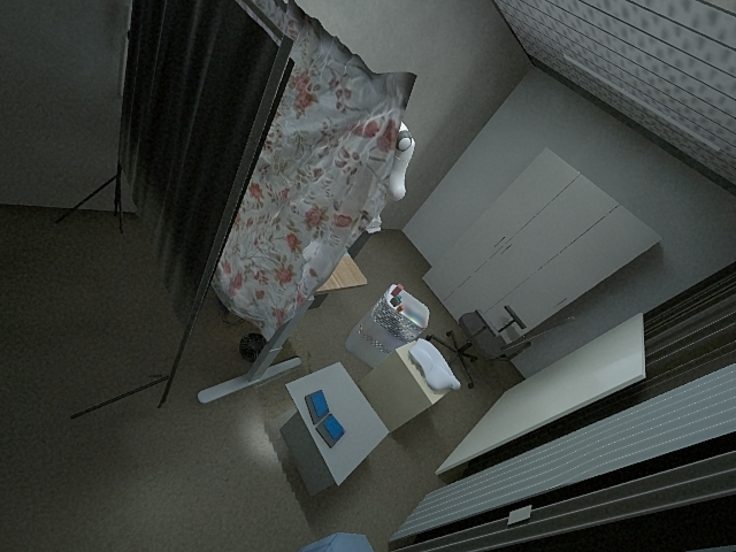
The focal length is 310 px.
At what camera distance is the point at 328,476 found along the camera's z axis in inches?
59.15

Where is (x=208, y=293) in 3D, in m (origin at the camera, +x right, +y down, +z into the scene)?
(-1.095, 0.123, 2.112)

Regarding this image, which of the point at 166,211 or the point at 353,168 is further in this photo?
the point at 166,211

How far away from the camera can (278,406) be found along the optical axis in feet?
6.074

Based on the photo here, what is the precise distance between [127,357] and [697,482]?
221.6 centimetres

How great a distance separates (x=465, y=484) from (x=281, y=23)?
2171mm

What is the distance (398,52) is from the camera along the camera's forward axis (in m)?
2.362

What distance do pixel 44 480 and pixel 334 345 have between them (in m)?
1.584

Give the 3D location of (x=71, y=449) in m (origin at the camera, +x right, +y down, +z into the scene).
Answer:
(-1.226, 0.717, 1.273)

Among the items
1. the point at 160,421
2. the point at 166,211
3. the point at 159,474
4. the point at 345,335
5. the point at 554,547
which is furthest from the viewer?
the point at 345,335

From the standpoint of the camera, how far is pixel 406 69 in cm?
251.9

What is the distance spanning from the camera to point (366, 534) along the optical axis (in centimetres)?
164.4

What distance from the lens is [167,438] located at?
4.800 ft

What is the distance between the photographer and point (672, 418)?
101.4cm

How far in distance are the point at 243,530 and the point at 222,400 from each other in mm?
608

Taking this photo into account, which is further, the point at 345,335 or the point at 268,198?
the point at 345,335

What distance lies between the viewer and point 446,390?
201.9 centimetres
